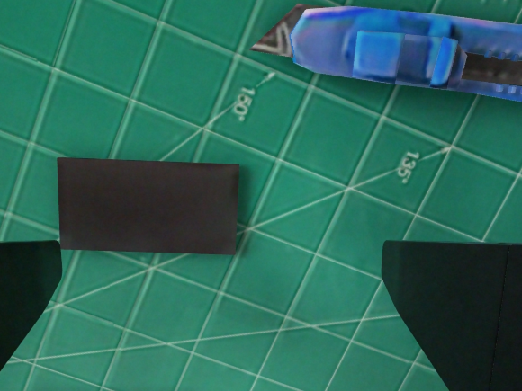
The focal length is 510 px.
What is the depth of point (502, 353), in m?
0.084
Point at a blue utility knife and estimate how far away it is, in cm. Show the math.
Pixel: (410, 42)
Edge pixels: (384, 82), (394, 9)
Size in the image = √((394 − 384)² + (82 − 9)²) = 74 px
Physical size ≈ 2.1 cm
Depth = focal length × physical size ÷ size in the image = 510 × 2.1 ÷ 74 = 14.5 cm
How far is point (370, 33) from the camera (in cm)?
14.2
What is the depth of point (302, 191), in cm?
16.8
